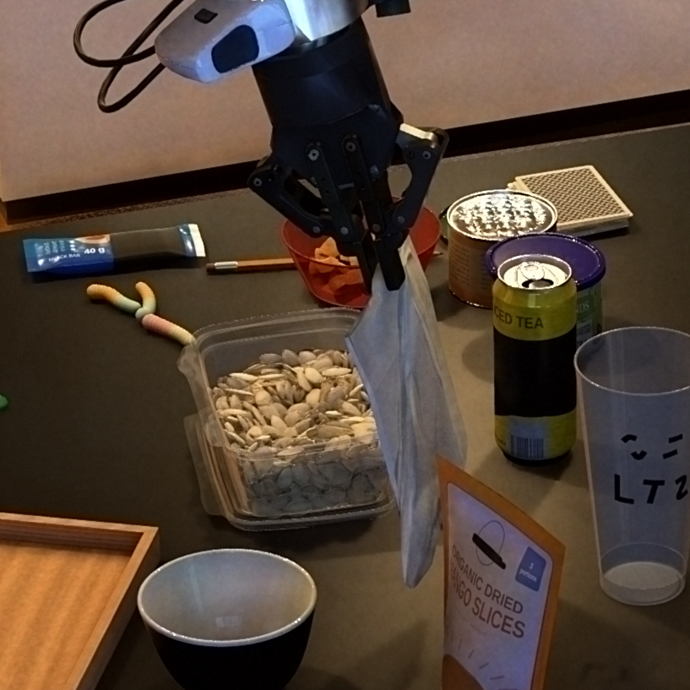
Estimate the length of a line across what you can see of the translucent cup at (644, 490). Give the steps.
Actual size: about 18.7 cm
Endpoints: (644, 326), (644, 605)
Apparent size = 605 - 326 = 279 px
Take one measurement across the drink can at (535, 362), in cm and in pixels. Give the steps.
Actual size: about 15.0 cm
Endpoints: (535, 255), (535, 466)
Apparent size = 466 - 255 = 211 px
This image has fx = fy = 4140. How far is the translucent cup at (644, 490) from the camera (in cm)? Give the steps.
Distance from the camera = focal length * actual size / apparent size = 4140 * 18.7 / 279 = 277.5 cm
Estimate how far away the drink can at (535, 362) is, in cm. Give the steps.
Distance from the camera = focal length * actual size / apparent size = 4140 * 15.0 / 211 = 294.3 cm
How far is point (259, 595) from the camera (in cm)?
271.1
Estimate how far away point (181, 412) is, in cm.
300.9
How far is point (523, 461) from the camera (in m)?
2.934
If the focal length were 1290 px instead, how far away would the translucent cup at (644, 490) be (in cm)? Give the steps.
Distance from the camera = focal length * actual size / apparent size = 1290 * 18.7 / 279 = 86.5 cm
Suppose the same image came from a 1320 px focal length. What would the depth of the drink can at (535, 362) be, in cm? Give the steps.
Distance from the camera = focal length * actual size / apparent size = 1320 * 15.0 / 211 = 93.8 cm
